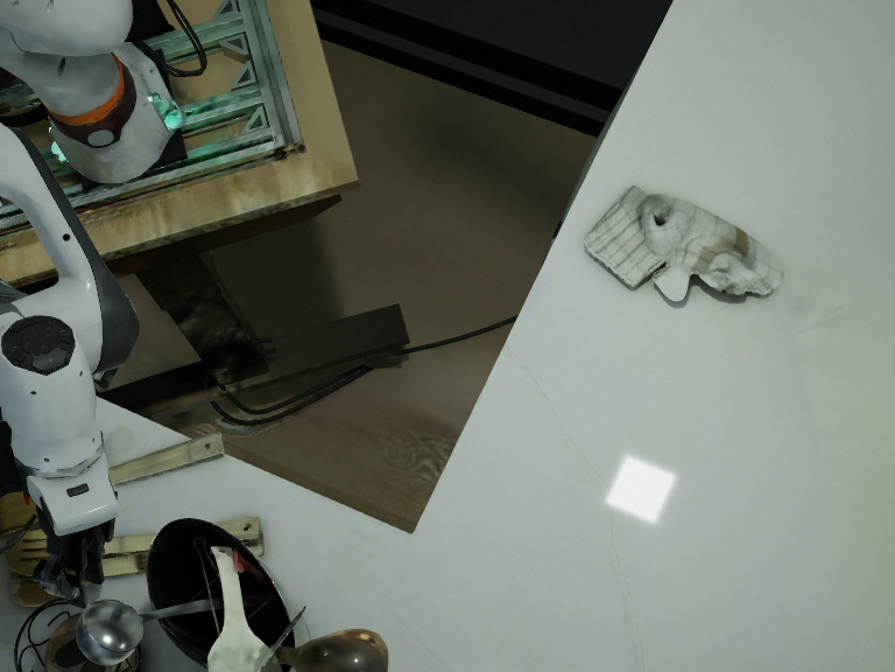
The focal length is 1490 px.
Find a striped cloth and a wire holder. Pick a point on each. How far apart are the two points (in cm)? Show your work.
Striped cloth: at (622, 237), depth ≈ 176.4 cm
Wire holder: at (19, 636), depth ≈ 161.4 cm
Difference in the image plane ≈ 80.5 cm
Depth difference = 176.4 - 161.4 = 15.0 cm
Straight-line distance = √(difference in the image plane² + depth difference²) = √(80.5² + 15.0²) = 81.9 cm
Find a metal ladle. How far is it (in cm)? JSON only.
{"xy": [115, 638], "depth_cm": 150.8}
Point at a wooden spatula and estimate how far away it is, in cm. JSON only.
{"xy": [174, 453], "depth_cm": 174.9}
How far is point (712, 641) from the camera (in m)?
1.593
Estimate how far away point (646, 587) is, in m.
1.624
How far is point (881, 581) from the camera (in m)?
1.592
